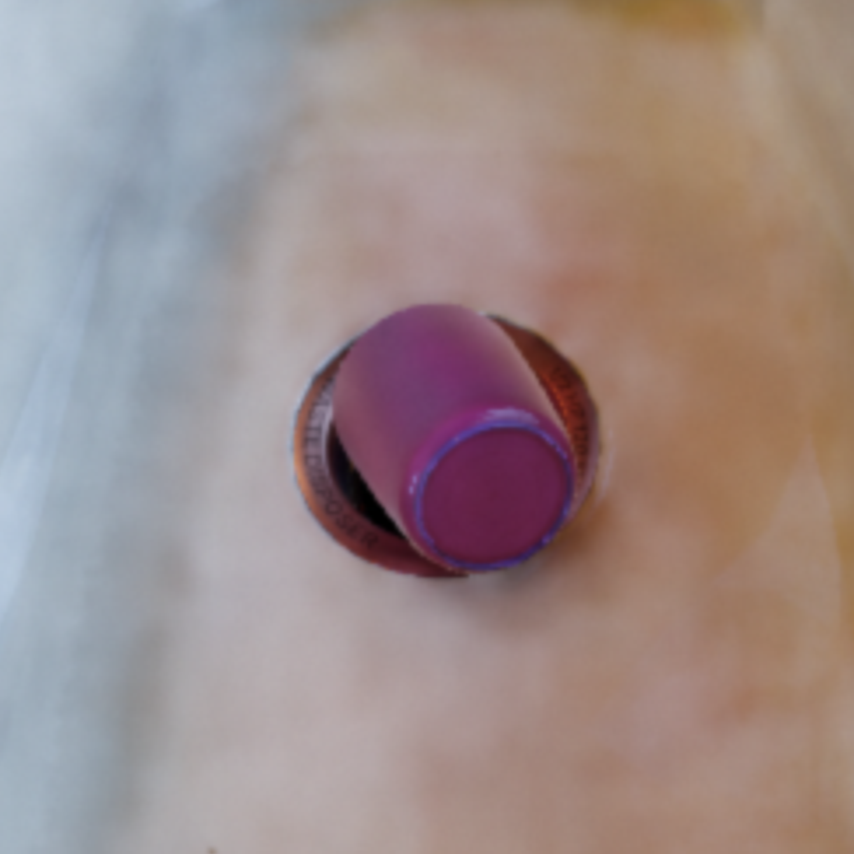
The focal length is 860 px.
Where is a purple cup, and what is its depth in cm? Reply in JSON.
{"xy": [498, 477], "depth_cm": 24.7}
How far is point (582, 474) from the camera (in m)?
0.294
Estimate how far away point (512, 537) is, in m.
0.254
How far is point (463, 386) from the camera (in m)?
0.252
